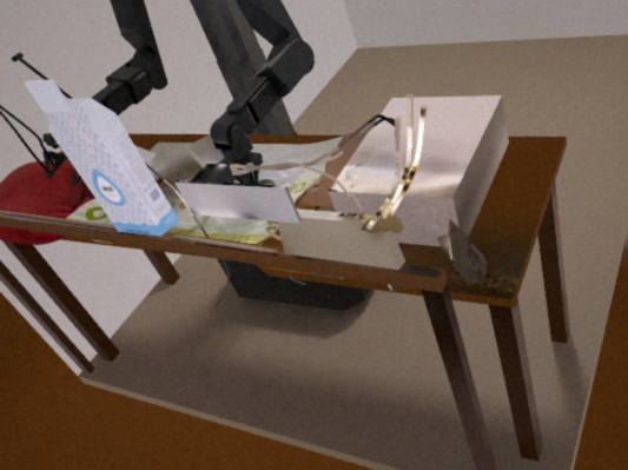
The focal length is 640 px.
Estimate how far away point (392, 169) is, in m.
1.449
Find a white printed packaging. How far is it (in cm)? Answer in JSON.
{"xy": [79, 126], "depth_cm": 134.8}
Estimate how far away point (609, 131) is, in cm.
281.5
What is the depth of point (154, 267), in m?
2.751
